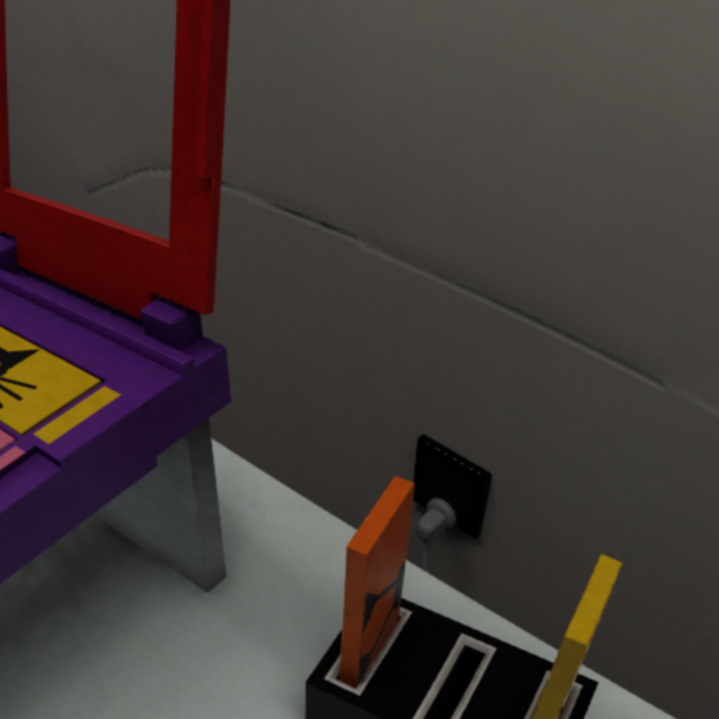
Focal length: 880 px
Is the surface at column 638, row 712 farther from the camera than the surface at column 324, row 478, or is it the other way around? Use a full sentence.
Looking at the surface at column 638, row 712 and the surface at column 324, row 478, the one further back is the surface at column 324, row 478.

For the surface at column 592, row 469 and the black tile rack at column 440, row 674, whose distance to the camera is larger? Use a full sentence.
For the surface at column 592, row 469 versus the black tile rack at column 440, row 674, the deeper object is the surface at column 592, row 469.

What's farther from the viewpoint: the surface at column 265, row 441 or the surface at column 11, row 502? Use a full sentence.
Given the surface at column 265, row 441 and the surface at column 11, row 502, the farther one from the lens is the surface at column 265, row 441.

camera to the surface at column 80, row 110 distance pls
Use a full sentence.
The surface at column 80, row 110 is at a depth of 1010 millimetres.

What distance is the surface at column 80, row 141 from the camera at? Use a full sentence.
Measured from the camera, the surface at column 80, row 141 is 1042 millimetres away.

